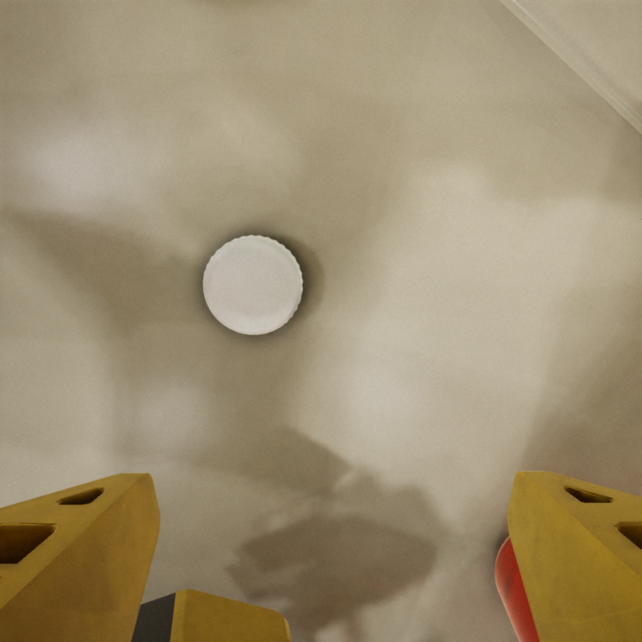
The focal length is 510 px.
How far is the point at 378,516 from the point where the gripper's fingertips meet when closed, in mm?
140

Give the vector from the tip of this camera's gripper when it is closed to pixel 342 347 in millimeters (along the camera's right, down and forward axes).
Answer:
(6, -22, 107)

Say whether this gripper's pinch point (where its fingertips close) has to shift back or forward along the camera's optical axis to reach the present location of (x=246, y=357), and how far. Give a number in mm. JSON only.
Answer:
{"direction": "forward", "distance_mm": 108}

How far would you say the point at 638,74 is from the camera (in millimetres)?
161

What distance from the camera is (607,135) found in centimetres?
18.0

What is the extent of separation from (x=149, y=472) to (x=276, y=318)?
0.092 metres

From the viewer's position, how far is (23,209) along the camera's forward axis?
0.189 meters

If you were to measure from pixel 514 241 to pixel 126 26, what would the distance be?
15.6 centimetres

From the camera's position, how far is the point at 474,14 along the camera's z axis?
170 mm

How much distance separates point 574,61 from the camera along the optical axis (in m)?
0.173

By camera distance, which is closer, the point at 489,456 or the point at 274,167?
the point at 274,167

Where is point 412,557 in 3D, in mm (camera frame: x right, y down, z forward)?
(41, 106, 229)

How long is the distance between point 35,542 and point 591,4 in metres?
0.188

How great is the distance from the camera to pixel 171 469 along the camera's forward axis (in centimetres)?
21.8

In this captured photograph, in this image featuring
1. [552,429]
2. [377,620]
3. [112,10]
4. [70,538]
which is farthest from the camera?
[377,620]

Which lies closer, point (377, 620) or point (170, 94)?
point (170, 94)

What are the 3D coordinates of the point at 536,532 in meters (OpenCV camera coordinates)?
(0.036, 0.035, 0.084)

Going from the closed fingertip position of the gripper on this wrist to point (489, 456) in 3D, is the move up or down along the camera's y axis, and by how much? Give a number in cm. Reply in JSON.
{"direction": "down", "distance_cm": 2.5}

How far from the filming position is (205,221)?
18.9 cm

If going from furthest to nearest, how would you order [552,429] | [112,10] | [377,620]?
[377,620] → [552,429] → [112,10]

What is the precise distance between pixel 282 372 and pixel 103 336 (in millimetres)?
72

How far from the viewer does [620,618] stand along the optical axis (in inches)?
2.42

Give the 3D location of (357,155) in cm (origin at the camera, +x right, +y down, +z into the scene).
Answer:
(1.3, -5.9, 18.3)

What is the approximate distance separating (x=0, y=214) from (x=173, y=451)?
0.373ft

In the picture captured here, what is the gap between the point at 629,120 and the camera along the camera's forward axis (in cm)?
17.9

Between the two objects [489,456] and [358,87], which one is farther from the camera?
[489,456]

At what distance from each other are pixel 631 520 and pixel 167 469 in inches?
7.33
